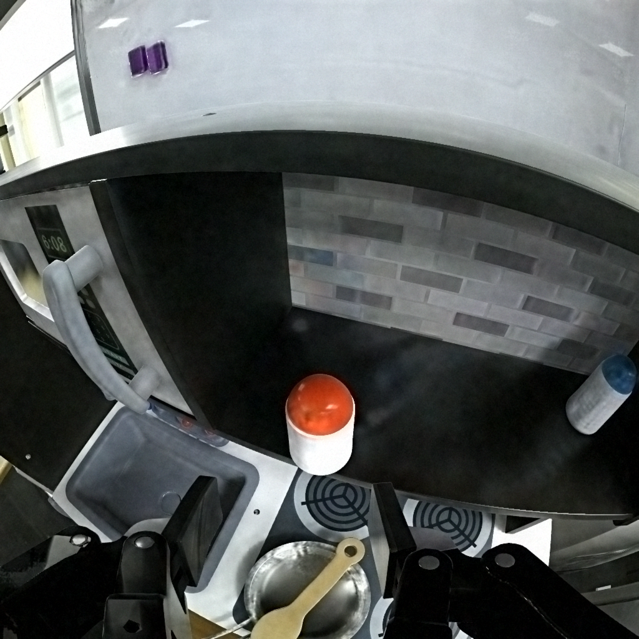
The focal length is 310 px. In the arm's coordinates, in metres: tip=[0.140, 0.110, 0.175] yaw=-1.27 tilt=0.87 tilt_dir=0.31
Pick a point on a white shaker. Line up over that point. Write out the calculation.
White shaker: pixel (316, 453)
Going straight down, the gripper lands at: (313, 552)
Gap right in the picture ≈ 0.007 m
Gap up in the picture ≈ 0.027 m
Picture right, in the arm's axes = (cos(yaw), sin(yaw)) = (cos(-1.27), sin(-1.27)) = (0.296, -0.955)
Picture up, in the arm's axes = (-sin(yaw), cos(yaw)) = (0.955, 0.296)
Move = gap right · picture right + gap up · picture up = 0.007 · (0.296, -0.955) + 0.027 · (0.955, 0.296) = (0.028, 0.001) m
Target = tip + move = (0.140, 0.110) + (0.028, 0.001) = (0.168, 0.111) m
Distance to move = √(0.028² + 0.001²) = 0.028 m
Lined up to begin with (within 0.02 m)? 0.028 ≥ 0.02, so no
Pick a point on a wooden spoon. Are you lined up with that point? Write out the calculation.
Wooden spoon: pixel (288, 624)
Going straight down, the gripper lands at: (313, 552)
Gap right in the picture ≈ -0.022 m
Gap up in the picture ≈ -0.081 m
Picture right, in the arm's axes = (cos(yaw), sin(yaw)) = (cos(-1.27), sin(-1.27)) = (0.296, -0.955)
Picture up, in the arm's axes = (-sin(yaw), cos(yaw)) = (0.955, 0.296)
Move = gap right · picture right + gap up · picture up = -0.022 · (0.296, -0.955) + (-0.081) · (0.955, 0.296) = (-0.084, -0.003) m
Target = tip + move = (0.140, 0.110) + (-0.084, -0.003) = (0.056, 0.107) m
Distance to move = √((-0.084)² + (-0.003)²) = 0.084 m
Lined up (within 0.02 m)? 0.084 ≥ 0.02, so no
